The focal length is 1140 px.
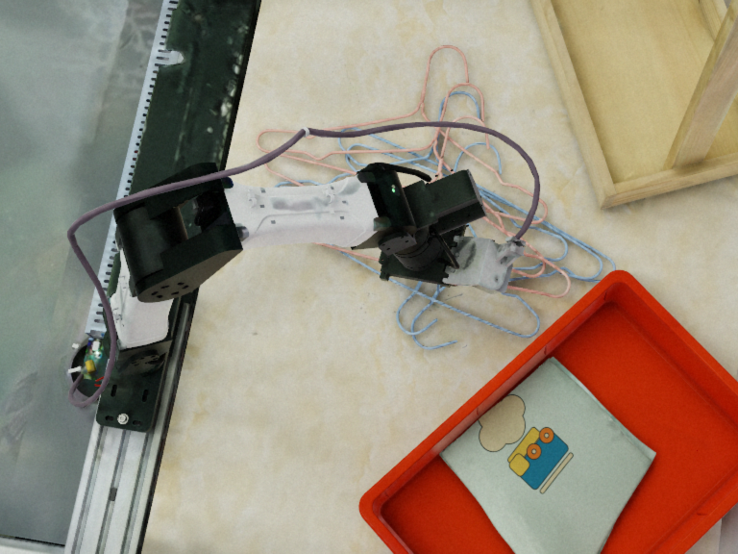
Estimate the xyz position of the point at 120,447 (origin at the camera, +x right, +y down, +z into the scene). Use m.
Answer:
(-0.316, 0.217, 1.457)

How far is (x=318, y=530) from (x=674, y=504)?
1.442 ft

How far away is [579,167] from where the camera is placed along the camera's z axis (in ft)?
4.986

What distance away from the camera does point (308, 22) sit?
1594mm

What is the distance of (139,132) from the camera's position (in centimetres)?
156.7

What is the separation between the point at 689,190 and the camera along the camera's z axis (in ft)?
4.936

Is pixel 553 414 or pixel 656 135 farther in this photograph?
pixel 656 135

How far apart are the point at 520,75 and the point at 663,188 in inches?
9.89

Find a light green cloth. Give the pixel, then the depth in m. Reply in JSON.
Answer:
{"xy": [539, 454], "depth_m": 1.401}

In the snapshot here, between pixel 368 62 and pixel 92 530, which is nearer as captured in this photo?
pixel 92 530

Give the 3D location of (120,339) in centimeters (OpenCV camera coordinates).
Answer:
(-28.1, 7.1, 129.6)

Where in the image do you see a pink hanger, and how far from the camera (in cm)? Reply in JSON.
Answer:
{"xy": [366, 151], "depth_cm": 151.6}

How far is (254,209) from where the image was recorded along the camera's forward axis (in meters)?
1.088

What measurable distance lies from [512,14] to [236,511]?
767mm

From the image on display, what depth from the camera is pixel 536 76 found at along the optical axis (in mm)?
1557

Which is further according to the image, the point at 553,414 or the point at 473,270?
the point at 553,414

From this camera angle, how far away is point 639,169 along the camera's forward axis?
1508 mm

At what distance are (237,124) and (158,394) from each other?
0.385m

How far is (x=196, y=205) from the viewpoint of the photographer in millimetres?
1068
